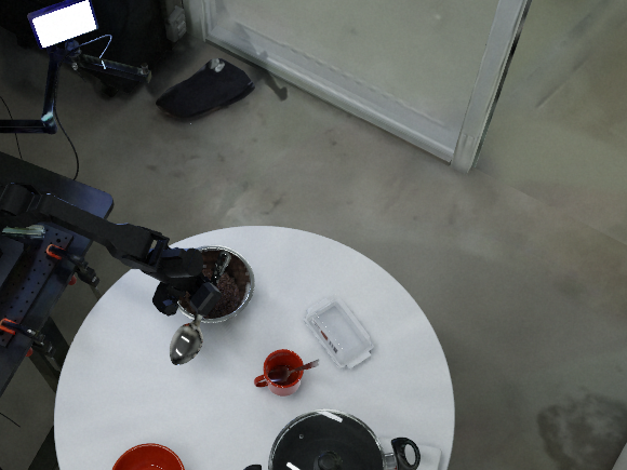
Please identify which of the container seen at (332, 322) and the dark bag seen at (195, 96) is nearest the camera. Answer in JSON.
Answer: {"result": "container"}
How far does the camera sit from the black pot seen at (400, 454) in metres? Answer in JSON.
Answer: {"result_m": 2.03}
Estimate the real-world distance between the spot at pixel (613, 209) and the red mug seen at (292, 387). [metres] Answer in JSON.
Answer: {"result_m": 1.64}
